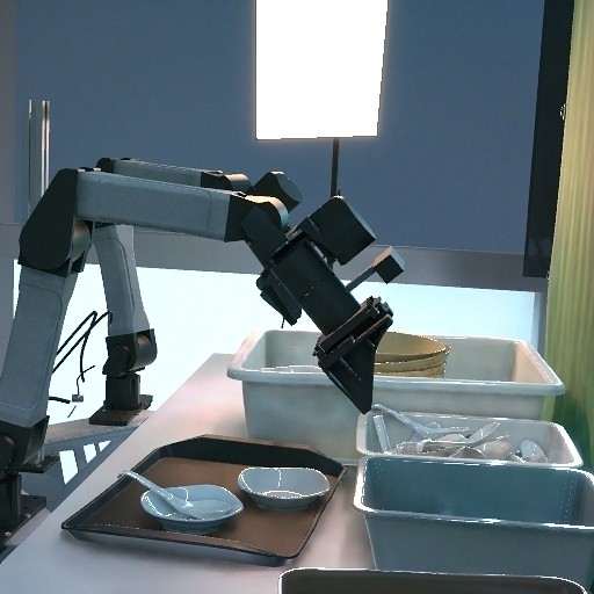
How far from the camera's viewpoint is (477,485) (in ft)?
4.59

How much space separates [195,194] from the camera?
124.7 cm

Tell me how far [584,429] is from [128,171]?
87.4 cm

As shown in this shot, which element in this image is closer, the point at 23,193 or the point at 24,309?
the point at 24,309

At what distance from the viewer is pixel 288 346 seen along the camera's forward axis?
2016 millimetres

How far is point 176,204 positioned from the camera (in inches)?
49.30

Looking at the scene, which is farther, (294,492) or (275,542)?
(294,492)

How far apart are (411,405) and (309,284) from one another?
1.562ft

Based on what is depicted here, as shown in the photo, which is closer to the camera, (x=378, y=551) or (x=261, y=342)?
(x=378, y=551)

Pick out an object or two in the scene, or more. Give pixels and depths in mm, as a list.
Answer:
- white spoon (483, 436): 1556 mm

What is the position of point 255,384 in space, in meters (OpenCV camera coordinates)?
(-0.064, 0.136, 1.661)

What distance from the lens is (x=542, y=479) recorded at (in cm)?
139.5

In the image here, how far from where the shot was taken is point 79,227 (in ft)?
4.26

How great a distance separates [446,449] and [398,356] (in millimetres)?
280

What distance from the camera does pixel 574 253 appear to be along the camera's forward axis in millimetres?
1830

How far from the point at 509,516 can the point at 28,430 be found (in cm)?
62.3

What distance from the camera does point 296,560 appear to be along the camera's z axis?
51.08 inches

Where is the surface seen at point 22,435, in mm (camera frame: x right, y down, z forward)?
(-335, 169, 1306)
